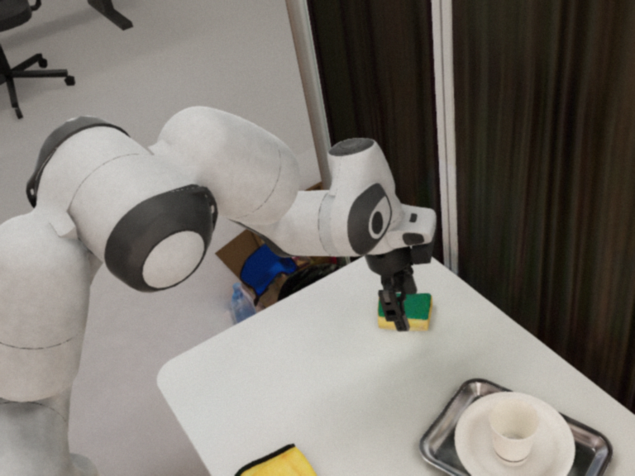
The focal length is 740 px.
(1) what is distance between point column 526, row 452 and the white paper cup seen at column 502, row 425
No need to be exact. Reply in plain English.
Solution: A string stretched from point column 526, row 452 to the white paper cup seen at column 502, row 425 would measure 6 centimeters.
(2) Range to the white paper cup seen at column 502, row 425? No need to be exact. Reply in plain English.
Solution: The white paper cup seen at column 502, row 425 sits 115 centimeters from the camera.
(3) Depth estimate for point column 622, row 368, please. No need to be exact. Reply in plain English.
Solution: Point column 622, row 368 sits 136 centimeters from the camera.
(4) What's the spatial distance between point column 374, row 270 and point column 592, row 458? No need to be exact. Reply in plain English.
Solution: Straight-line distance, point column 374, row 270 to point column 592, row 458: 44 centimeters.
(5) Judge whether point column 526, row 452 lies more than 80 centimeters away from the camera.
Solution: yes
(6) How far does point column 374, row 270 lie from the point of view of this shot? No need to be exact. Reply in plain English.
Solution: The estimated depth of point column 374, row 270 from the camera is 118 centimeters.
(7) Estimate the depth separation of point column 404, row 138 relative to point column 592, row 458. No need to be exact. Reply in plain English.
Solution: How much farther point column 404, row 138 is than point column 592, row 458 from the camera: 49 centimeters.
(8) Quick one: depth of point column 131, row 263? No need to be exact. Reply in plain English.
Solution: Point column 131, row 263 sits 67 centimeters from the camera.
